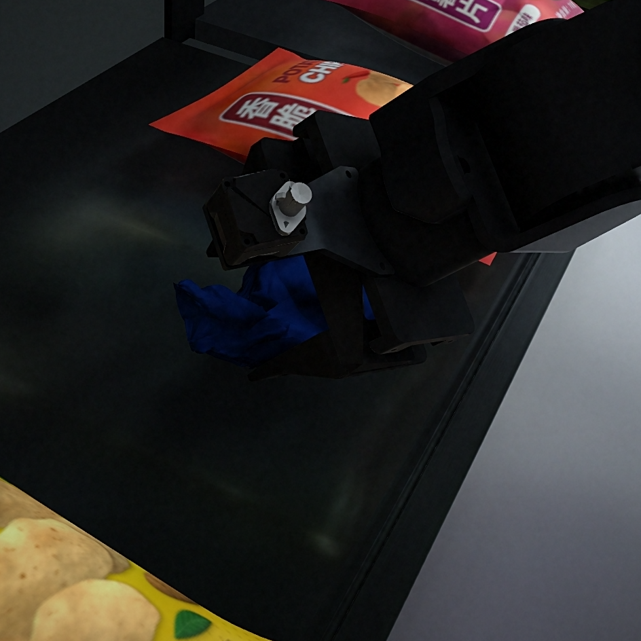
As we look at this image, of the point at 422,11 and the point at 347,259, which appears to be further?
the point at 422,11

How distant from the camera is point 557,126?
1.055ft

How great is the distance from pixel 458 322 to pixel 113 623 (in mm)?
188

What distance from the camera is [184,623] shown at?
12.32 inches

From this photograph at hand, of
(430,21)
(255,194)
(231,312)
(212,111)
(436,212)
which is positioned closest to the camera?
(255,194)

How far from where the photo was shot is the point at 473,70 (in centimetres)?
34.3

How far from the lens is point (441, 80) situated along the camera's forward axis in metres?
0.35

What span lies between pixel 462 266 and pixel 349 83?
0.993 feet

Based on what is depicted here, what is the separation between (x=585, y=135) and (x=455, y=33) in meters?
0.49

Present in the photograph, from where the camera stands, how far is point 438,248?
1.192ft

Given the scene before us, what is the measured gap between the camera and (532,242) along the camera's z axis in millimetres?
333

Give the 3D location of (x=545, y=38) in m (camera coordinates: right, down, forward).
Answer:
(0.078, -0.098, 0.325)

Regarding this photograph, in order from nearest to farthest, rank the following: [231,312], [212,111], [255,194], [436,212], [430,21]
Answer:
[255,194], [436,212], [231,312], [212,111], [430,21]

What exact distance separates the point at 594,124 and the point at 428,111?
0.207ft

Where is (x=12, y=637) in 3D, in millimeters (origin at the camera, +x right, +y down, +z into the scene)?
(-92, 95, 282)

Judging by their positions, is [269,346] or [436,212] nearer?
[436,212]

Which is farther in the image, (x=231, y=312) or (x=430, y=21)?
(x=430, y=21)

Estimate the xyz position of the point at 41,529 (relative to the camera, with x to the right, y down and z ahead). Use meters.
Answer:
(-0.094, 0.071, 0.319)

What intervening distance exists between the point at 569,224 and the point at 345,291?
0.09 metres

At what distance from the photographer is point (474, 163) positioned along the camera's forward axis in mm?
354

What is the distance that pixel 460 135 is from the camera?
1.161 ft

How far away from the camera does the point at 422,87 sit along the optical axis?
0.35 metres

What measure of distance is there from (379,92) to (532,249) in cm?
32.3
